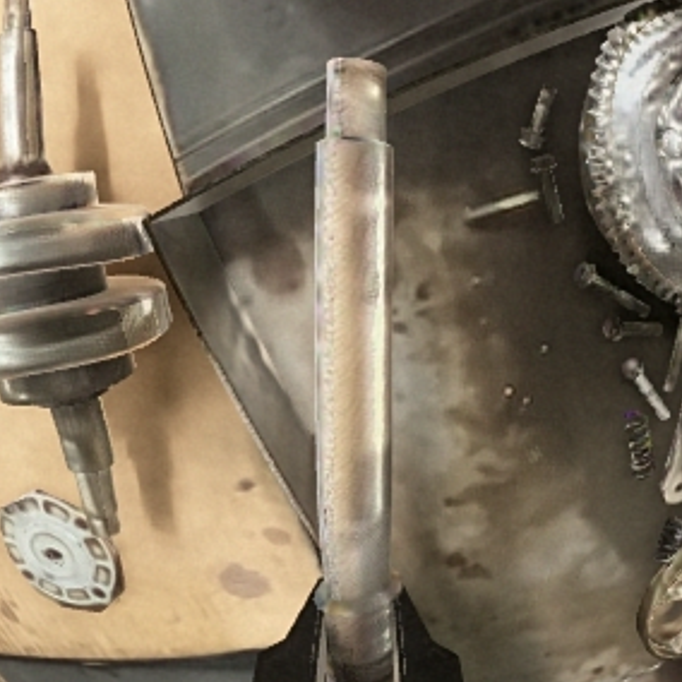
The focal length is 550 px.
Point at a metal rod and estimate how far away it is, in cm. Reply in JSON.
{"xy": [359, 236], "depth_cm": 9.9}
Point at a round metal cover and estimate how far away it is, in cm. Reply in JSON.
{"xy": [668, 625], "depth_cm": 25.1}
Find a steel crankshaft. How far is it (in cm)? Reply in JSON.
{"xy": [27, 322], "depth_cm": 13.5}
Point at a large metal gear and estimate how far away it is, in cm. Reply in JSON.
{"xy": [675, 126], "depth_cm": 15.7}
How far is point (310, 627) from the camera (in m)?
0.10
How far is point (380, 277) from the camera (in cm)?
10.3
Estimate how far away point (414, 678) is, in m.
0.09
